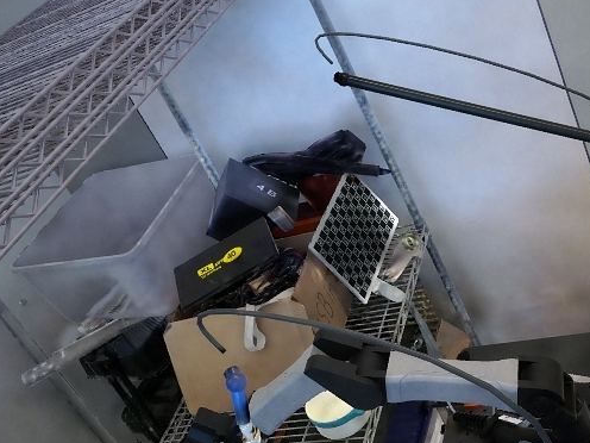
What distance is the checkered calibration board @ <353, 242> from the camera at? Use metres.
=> 1.92 metres
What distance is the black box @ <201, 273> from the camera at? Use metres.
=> 1.88 metres
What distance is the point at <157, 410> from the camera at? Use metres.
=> 2.40 metres
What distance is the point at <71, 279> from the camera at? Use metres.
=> 2.13 metres
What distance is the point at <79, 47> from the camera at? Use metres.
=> 1.20 metres
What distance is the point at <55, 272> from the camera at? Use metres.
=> 2.13 metres
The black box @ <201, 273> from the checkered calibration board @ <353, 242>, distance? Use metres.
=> 0.37 metres
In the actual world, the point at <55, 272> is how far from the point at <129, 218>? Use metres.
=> 0.41 metres
